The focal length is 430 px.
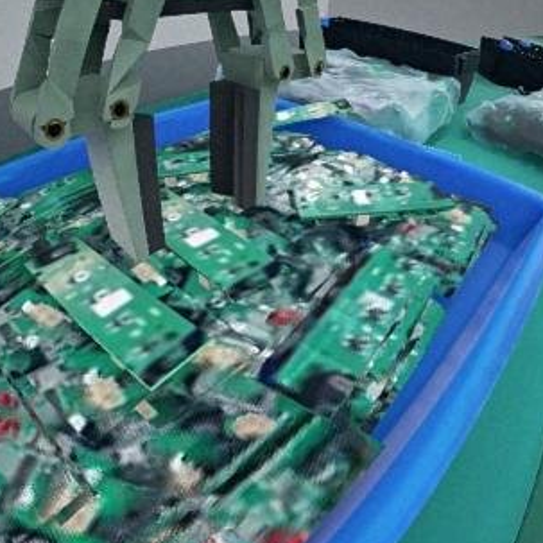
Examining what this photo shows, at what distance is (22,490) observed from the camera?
0.09 m

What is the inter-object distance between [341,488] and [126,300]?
0.09m

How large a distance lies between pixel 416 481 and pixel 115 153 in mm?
119

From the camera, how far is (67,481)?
98mm

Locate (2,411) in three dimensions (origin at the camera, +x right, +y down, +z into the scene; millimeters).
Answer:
(-84, 44, 112)

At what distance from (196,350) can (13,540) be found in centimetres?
7.8

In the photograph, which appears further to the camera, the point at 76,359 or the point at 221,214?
the point at 221,214

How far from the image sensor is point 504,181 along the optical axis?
218 millimetres

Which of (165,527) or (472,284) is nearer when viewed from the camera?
(165,527)

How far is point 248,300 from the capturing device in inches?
6.40

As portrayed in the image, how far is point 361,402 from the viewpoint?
0.405 ft

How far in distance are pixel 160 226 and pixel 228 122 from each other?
0.05 metres

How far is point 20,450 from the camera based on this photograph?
10.3 cm

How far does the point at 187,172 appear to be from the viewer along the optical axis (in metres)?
0.22

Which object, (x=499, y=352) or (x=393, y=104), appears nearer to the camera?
(x=499, y=352)

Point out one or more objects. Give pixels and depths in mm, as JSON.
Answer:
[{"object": "green circuit board", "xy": [196, 239], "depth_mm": 172}]

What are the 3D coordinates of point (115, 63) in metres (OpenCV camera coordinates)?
(-0.043, -0.054, 0.100)

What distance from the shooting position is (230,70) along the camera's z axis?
154 mm
